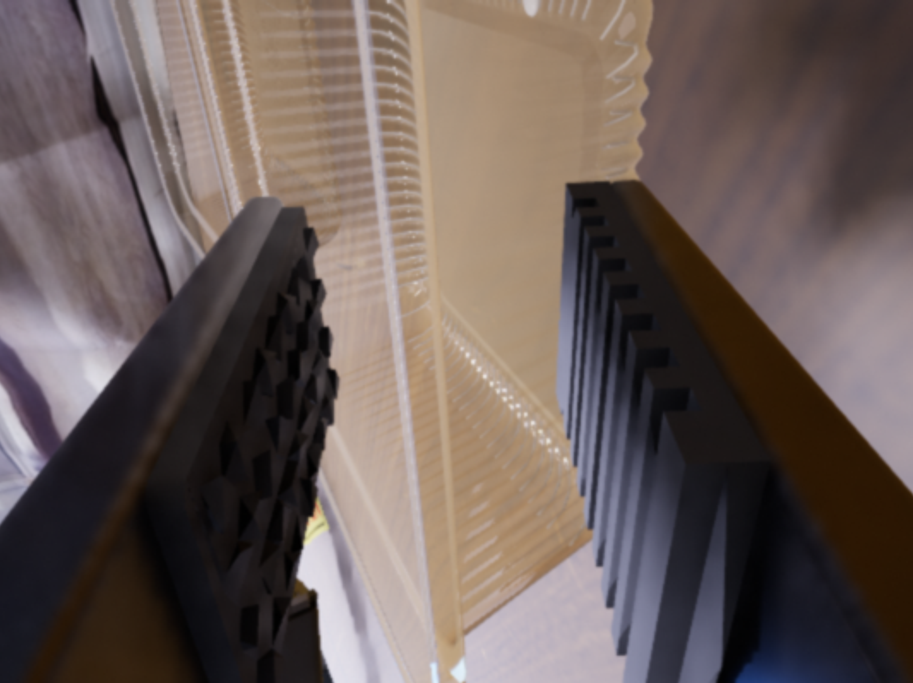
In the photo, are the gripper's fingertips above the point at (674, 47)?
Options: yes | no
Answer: no
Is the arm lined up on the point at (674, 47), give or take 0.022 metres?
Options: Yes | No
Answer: No
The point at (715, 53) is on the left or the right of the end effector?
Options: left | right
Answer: right
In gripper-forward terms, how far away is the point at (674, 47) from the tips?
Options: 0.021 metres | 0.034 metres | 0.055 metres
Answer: 0.034 metres
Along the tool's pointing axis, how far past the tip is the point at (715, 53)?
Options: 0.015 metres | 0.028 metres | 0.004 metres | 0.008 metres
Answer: 0.028 metres
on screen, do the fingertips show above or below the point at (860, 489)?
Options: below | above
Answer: above
